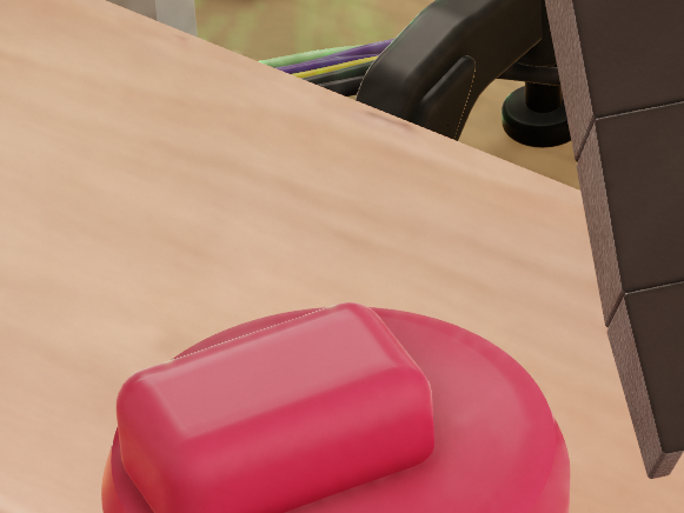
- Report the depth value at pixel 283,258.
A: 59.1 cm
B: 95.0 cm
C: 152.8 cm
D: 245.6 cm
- B
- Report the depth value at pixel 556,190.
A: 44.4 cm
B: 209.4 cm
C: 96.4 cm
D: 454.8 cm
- C
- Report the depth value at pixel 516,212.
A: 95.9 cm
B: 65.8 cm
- A
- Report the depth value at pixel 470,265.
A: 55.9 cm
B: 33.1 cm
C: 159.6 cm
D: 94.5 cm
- D
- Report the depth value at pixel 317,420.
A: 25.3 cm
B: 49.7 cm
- B
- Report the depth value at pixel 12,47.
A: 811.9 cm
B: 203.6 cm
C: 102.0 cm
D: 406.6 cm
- C
